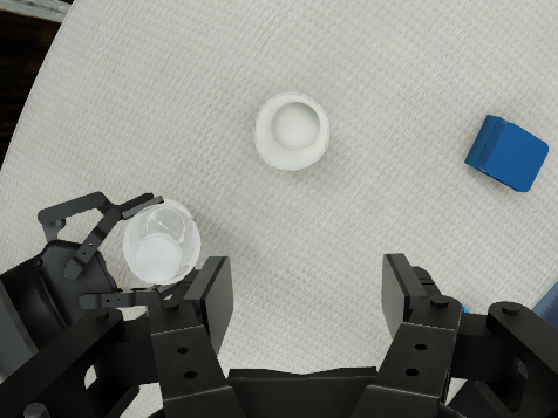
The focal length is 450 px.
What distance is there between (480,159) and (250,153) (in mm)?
249

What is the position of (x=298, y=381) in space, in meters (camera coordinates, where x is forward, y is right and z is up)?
(0.084, 0.003, -0.034)

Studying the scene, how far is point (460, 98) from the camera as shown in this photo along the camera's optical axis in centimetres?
45.7

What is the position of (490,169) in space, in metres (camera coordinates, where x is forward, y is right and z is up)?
(0.416, 0.212, 0.042)

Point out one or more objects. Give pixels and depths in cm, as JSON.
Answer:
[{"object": "white paper cup", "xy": [290, 122], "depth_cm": 47.6}, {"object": "blue block", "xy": [502, 150], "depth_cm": 40.9}]

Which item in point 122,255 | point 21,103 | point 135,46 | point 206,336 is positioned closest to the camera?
point 206,336

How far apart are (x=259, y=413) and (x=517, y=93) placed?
0.493 metres

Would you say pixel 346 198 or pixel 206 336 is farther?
pixel 346 198

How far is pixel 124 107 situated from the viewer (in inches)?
19.51

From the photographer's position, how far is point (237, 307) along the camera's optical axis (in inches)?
21.55

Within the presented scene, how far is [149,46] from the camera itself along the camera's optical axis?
475 mm

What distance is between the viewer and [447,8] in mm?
432

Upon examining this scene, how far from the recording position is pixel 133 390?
0.112 m

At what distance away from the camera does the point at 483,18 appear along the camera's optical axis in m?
0.430

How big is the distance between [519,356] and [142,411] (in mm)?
646

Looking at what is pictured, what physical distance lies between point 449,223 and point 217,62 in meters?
0.320

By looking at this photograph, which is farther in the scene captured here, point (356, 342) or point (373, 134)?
point (356, 342)

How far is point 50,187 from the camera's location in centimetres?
53.1
